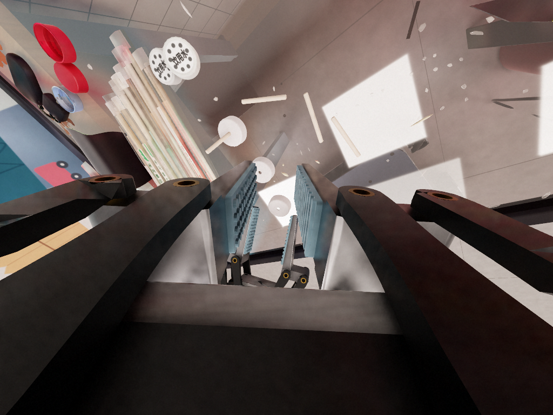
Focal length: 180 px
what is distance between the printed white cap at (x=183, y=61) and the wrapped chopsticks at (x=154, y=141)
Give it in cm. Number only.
10.9
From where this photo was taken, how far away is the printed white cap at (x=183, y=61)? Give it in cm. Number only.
16.0
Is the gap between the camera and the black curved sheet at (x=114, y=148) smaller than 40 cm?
Yes
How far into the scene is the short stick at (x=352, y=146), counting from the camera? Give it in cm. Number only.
17.2
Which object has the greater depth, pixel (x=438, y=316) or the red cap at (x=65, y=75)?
red cap at (x=65, y=75)
